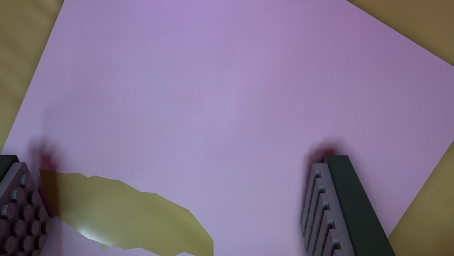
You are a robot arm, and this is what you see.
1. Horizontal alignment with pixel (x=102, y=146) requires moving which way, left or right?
left
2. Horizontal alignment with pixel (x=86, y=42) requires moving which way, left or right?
left
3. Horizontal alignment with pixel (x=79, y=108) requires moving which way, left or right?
left
